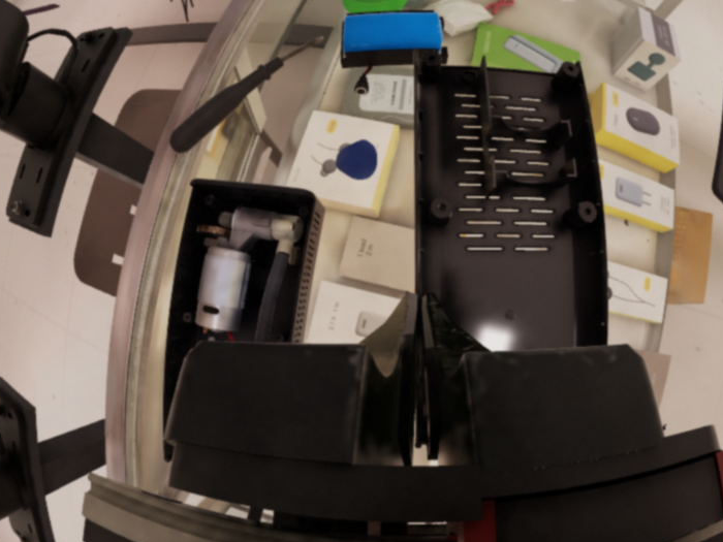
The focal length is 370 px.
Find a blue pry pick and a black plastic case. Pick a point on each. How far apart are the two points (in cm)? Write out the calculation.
Blue pry pick: at (357, 164), depth ≈ 22.9 cm
Black plastic case: at (542, 292), depth ≈ 15.9 cm
Difference across the image ≈ 12.4 cm
Depth difference = 22.9 - 15.9 = 7.0 cm
Distance = √(difference across the image² + depth difference²) = √(12.4² + 7.0²) = 14.2 cm
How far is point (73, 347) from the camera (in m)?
0.900
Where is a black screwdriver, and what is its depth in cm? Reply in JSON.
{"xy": [199, 117], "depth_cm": 20.9}
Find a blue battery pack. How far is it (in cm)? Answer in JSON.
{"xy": [402, 34], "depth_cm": 21.6}
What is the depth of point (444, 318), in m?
0.110
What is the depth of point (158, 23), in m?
1.010
